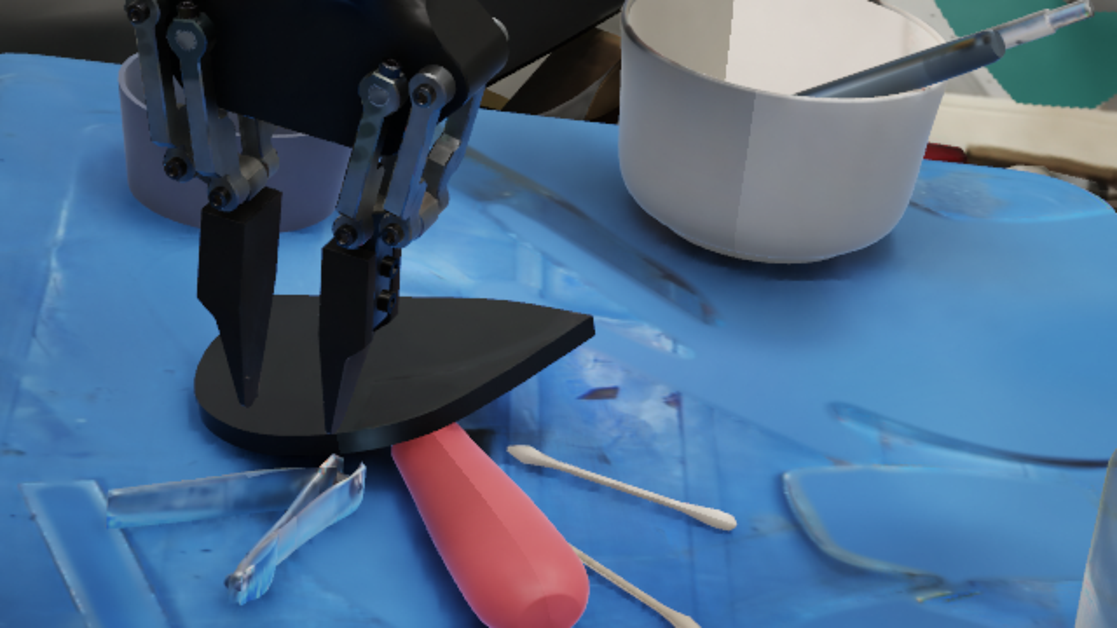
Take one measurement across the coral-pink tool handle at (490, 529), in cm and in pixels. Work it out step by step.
Real size ≈ 2.9 cm
Edge pixels: (443, 561), (532, 502)
Size in pixels = sqrt((532 - 443)^2 + (561 - 502)^2) = 107 px
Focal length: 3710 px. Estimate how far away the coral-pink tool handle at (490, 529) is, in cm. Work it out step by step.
Distance from the camera = focal length * real size / size in pixels = 3710 * 2.9 / 107 = 100.6 cm
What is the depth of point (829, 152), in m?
1.162
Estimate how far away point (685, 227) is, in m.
1.187
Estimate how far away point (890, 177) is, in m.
1.182
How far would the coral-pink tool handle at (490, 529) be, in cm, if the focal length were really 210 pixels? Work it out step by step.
Distance from the camera = focal length * real size / size in pixels = 210 * 2.9 / 107 = 5.7 cm
